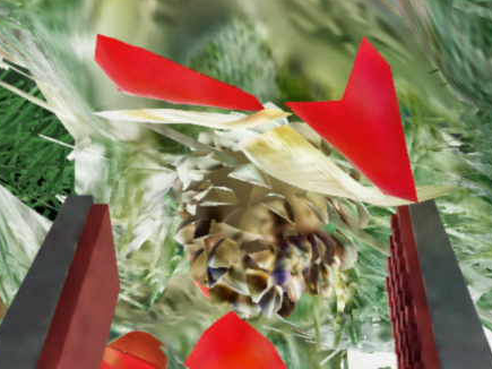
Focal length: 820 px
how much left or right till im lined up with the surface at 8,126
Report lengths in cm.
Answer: 8.1 centimetres to the left
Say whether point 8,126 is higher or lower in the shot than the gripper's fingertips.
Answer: higher
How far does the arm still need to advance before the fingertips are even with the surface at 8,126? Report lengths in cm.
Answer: 9.7 centimetres
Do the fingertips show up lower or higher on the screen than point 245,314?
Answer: higher
